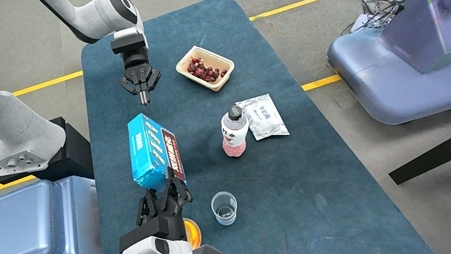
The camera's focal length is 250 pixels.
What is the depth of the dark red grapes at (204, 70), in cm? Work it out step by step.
Actual size ≈ 11.1 cm
Edges: (189, 63), (218, 77)
Size in the image = √((218 - 189)² + (77 - 63)²) = 32 px
Distance = focal length · actual size / size in the image = 250 · 11.1 / 32 = 86.7 cm
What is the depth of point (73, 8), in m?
0.684
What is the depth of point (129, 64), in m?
0.710
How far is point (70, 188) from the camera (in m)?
0.797
